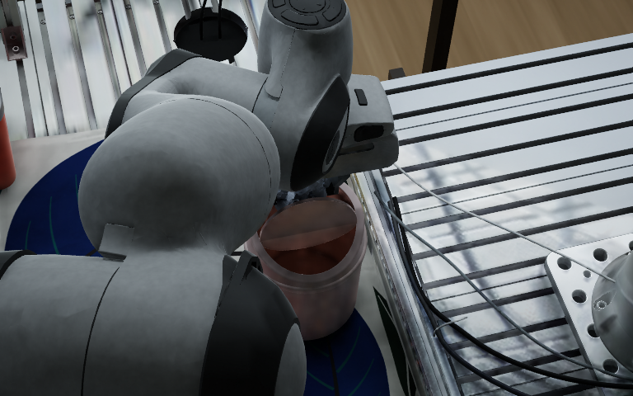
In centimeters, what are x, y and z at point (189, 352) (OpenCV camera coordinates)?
(-6.8, 8.3, 63.1)

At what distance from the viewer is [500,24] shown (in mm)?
2654

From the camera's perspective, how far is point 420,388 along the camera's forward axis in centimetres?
133.0

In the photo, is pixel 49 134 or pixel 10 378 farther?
pixel 49 134

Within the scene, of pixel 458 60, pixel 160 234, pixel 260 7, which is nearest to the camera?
pixel 160 234

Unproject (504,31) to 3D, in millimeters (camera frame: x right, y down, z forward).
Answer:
(419, -371, 2642)

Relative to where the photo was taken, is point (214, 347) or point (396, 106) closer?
point (214, 347)

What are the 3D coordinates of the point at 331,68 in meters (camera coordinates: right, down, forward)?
(0.013, -0.113, 1.028)

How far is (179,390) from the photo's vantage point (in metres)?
0.629

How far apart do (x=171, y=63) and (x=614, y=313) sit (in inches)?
22.52

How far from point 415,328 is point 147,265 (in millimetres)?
679

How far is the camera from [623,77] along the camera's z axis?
1.520 m

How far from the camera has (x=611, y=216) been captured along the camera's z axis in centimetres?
141.4

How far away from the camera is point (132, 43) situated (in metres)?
1.629

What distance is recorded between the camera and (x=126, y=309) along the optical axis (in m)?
0.642

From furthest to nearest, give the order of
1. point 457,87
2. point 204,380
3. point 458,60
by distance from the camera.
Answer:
point 458,60 → point 457,87 → point 204,380

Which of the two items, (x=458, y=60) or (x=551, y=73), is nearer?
(x=551, y=73)

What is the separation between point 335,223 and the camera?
1.270 meters

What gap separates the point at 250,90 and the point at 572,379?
0.508 m

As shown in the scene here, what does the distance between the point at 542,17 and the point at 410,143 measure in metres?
1.311

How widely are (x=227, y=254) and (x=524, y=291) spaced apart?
69.5 centimetres

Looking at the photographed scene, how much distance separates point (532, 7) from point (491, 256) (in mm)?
1440

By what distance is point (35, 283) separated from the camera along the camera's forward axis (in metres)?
0.658
